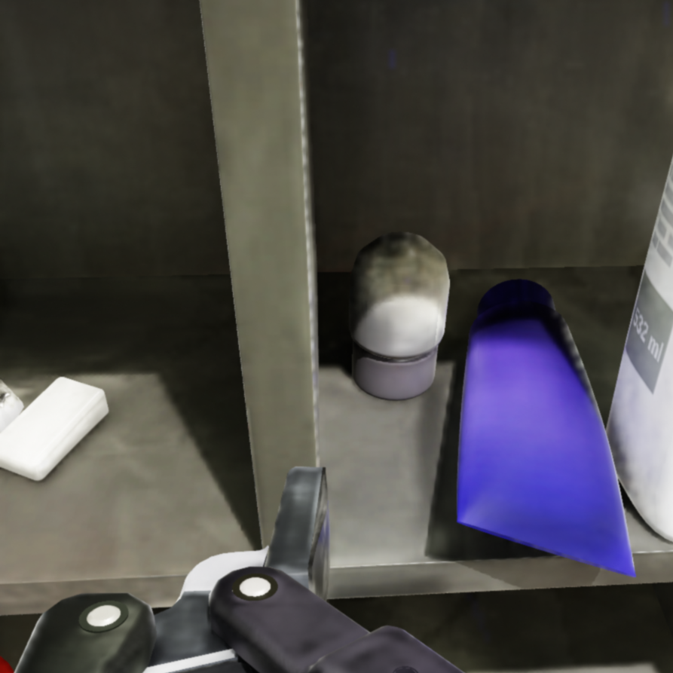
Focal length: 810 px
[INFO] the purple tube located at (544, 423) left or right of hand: right
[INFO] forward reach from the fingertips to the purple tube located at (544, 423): 127 mm
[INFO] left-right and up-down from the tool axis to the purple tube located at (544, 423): right by 29 mm and down by 40 mm
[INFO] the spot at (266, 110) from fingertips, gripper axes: left by 58 mm, up by 72 mm and forward by 44 mm
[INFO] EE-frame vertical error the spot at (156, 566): down by 85 mm
